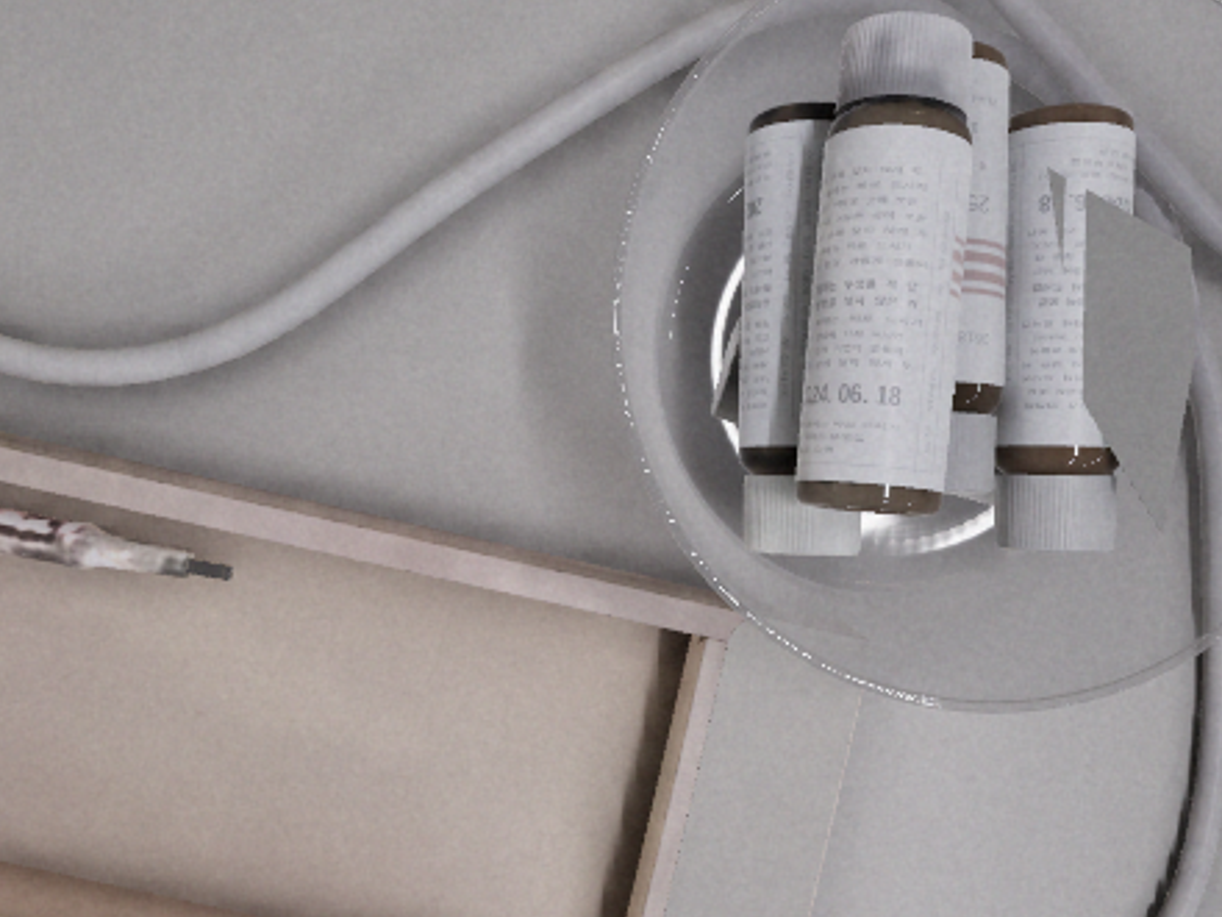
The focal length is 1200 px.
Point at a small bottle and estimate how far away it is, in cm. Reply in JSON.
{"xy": [851, 426], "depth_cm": 18.5}
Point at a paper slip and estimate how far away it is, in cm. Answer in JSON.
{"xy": [1153, 295], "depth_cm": 20.6}
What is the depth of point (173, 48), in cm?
24.2
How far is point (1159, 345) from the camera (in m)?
0.206
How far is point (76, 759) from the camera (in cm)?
24.5
